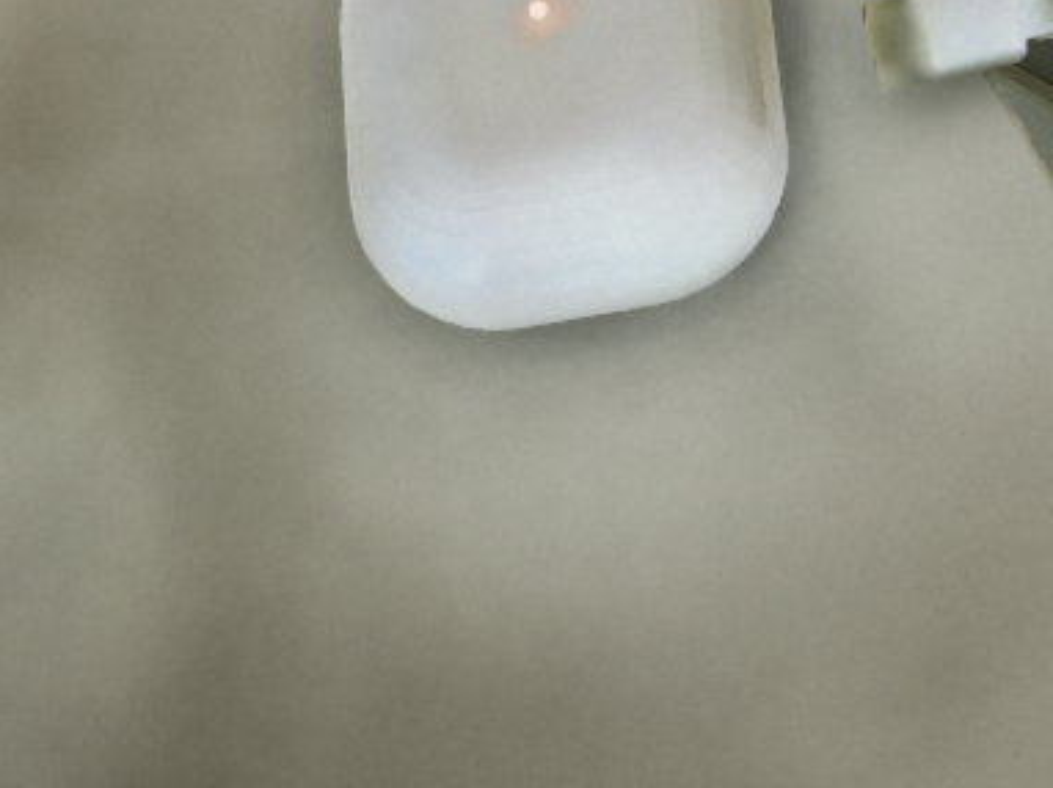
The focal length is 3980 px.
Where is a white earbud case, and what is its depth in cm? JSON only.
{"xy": [610, 155], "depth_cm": 40.9}
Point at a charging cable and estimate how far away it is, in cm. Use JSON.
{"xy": [924, 50], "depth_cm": 42.3}
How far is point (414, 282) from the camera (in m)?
0.416
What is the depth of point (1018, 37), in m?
0.421
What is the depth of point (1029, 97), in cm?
101.4
